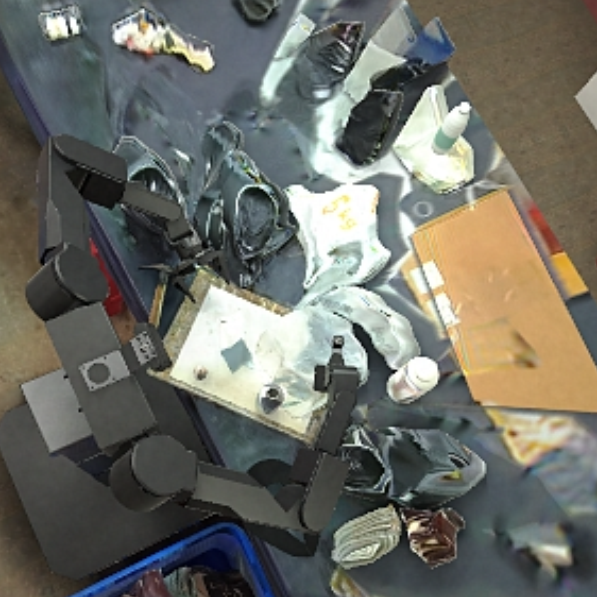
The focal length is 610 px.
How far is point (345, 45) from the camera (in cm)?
187.0
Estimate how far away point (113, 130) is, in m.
1.79
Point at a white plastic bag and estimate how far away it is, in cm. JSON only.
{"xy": [330, 217], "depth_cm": 174.4}
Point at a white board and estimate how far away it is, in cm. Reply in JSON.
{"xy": [239, 313], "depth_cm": 169.7}
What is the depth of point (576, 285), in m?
1.92
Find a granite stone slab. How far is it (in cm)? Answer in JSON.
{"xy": [183, 319], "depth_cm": 167.0}
